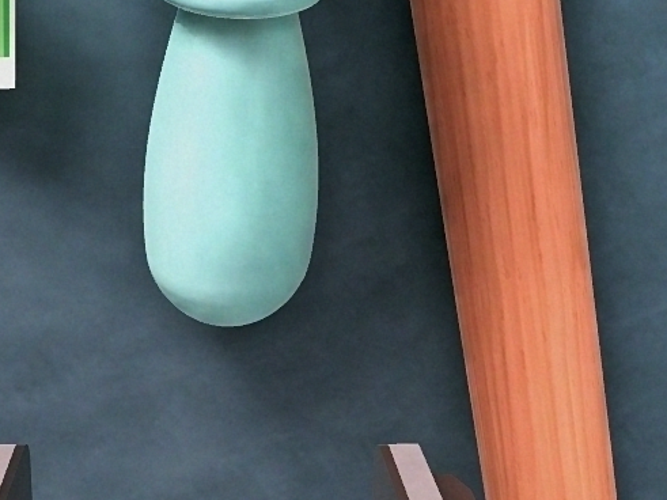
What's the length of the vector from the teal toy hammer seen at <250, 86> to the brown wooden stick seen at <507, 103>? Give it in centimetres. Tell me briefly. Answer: approx 4.6 centimetres
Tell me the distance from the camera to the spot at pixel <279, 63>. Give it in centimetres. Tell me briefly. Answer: 17.2 centimetres from the camera.
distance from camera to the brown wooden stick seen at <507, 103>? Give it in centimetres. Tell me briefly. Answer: It's 18.9 centimetres away.
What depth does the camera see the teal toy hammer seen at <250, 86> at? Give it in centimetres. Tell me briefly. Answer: I'd estimate 17.1 centimetres.
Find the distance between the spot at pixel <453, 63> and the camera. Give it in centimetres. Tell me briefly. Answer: Somewhere near 18.9 centimetres.
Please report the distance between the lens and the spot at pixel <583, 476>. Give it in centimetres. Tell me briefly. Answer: 21.4 centimetres from the camera.
